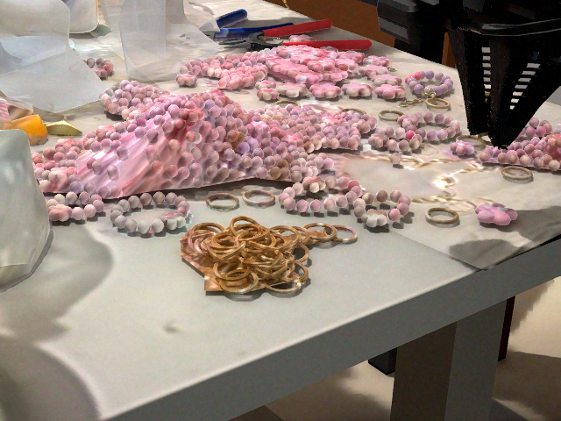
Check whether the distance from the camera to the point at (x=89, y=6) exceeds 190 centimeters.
No
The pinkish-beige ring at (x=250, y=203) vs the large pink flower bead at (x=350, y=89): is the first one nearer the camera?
Yes
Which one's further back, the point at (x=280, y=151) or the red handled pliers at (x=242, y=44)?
The red handled pliers at (x=242, y=44)
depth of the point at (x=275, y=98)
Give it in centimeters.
Around 90.7 centimeters
